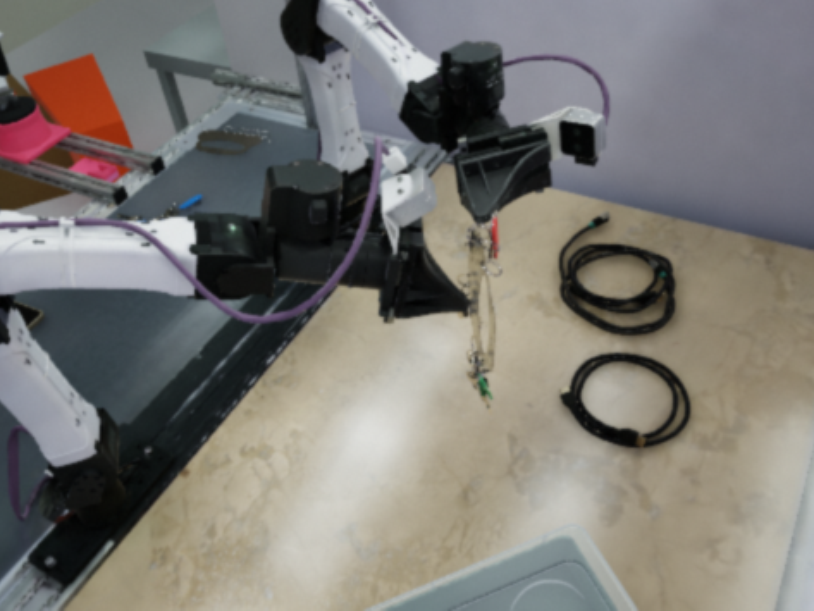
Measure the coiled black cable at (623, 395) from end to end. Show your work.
Actual span: about 15.7 cm
Opposite edges: (587, 359), (668, 440)
Span in the image = sqrt((668 - 587)^2 + (440 - 359)^2) = 115 px
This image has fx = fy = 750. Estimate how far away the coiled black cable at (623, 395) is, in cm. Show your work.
Depth = focal length * actual span / span in the image = 750 * 15.7 / 115 = 102.4 cm
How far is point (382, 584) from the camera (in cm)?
86.4
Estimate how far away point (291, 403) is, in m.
1.067
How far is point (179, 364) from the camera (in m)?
1.134
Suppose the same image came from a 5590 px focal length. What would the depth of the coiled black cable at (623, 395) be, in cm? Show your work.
Depth = focal length * actual span / span in the image = 5590 * 15.7 / 115 = 763.2 cm
